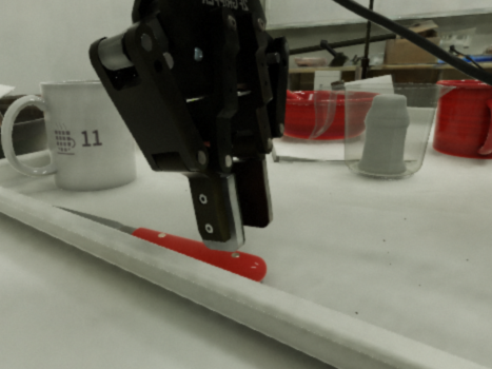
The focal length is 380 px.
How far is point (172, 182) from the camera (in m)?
0.361
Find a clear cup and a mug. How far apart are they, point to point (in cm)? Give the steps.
Clear cup: pixel (392, 110), depth ≈ 32.3 cm
Mug: pixel (93, 151), depth ≈ 33.1 cm
Gap across the image ≈ 25.9 cm
Depth gap = 33.1 − 32.3 = 0.8 cm
Total distance = √(gap across the image² + depth gap²) = √(25.9² + 0.8²) = 25.9 cm
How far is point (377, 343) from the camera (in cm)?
11.6
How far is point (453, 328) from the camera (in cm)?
15.7
